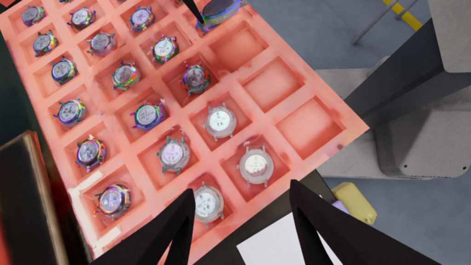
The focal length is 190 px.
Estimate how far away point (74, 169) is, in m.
0.27
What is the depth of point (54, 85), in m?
0.32
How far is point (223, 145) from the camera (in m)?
0.25
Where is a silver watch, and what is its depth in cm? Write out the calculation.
Location: (92, 151)
Endpoints: (75, 162), (104, 143)
Size in pixels = √((104 − 75)² + (162 − 143)²) = 35 px
Actual size ≈ 4.7 cm
Distance from the camera = focal length × actual size / size in pixels = 190 × 4.7 / 35 = 25.5 cm
